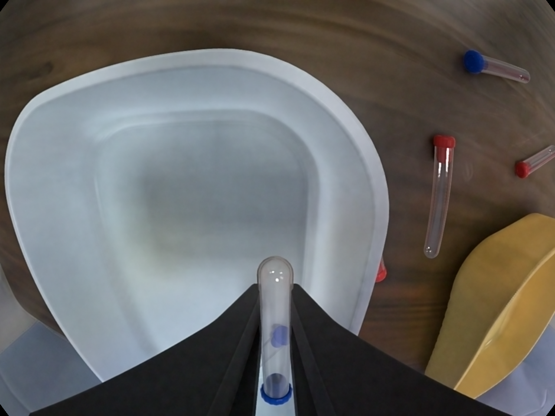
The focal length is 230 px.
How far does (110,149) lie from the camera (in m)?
0.11

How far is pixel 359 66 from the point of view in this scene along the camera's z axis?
10.3 centimetres

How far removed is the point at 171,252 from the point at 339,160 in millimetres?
115

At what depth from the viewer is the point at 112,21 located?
86 millimetres

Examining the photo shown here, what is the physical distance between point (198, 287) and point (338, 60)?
0.526 feet

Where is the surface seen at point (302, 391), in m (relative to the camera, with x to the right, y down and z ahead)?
(0.007, 0.052, 0.051)

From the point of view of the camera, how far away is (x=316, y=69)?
10.4cm

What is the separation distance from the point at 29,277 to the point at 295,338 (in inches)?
12.41

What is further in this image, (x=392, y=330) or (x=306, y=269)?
(x=392, y=330)

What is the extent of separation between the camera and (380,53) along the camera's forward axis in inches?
3.92

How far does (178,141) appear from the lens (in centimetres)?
11.3

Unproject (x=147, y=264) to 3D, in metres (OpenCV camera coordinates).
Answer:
(-0.088, 0.038, 0.139)

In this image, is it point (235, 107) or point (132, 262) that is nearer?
point (235, 107)

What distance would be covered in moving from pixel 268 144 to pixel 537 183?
25.7cm

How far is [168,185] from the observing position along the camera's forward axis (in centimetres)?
12.1

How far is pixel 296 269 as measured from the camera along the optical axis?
0.14 meters

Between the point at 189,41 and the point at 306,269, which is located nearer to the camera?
the point at 189,41
